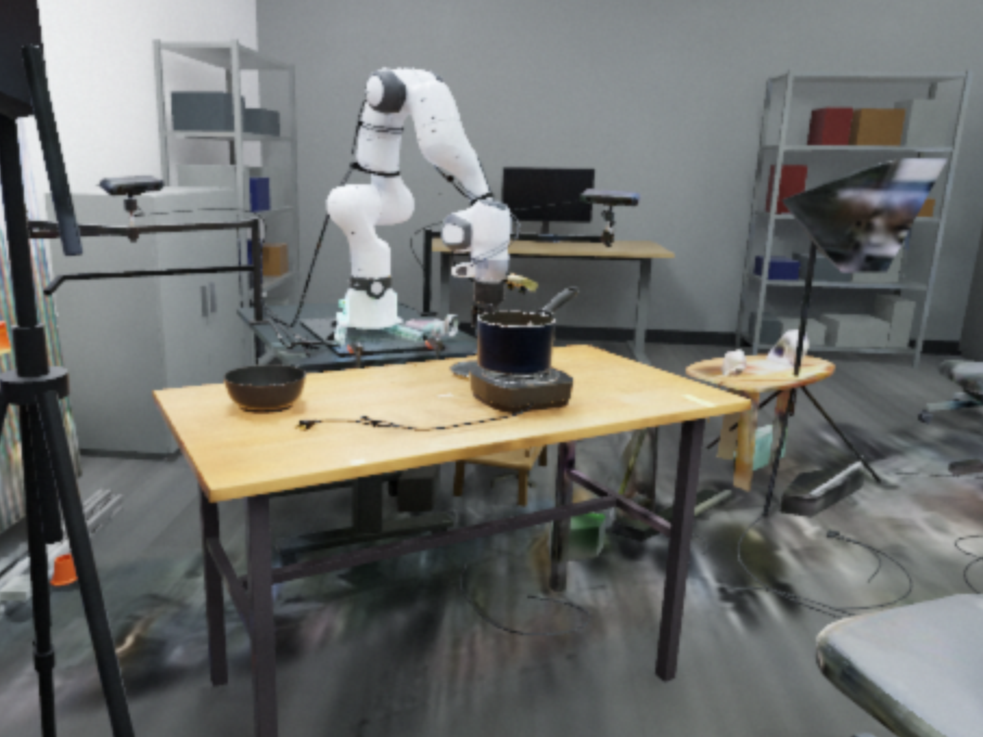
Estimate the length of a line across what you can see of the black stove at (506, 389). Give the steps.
Physical size ~ 21.4 cm
Edges: (471, 388), (572, 391)
Size in pixels = sqrt((572 - 471)**2 + (391 - 388)**2) = 101 px
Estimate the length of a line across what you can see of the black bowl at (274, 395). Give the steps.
Physical size ~ 15.6 cm
Edges: (226, 389), (303, 389)
Size in pixels = 303 - 226 = 77 px
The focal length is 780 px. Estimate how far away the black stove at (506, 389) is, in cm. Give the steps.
Depth = focal length * physical size / size in pixels = 780 * 21.4 / 101 = 165.3 cm
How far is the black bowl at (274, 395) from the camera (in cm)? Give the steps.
Depth = focal length * physical size / size in pixels = 780 * 15.6 / 77 = 158.0 cm
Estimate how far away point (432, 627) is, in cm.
216.2
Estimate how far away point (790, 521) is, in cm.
284.2
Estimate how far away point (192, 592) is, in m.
2.316
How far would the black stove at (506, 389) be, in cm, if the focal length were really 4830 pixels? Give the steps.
Depth = focal length * physical size / size in pixels = 4830 * 21.4 / 101 = 1023.4 cm
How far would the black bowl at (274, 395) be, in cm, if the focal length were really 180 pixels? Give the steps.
Depth = focal length * physical size / size in pixels = 180 * 15.6 / 77 = 36.5 cm
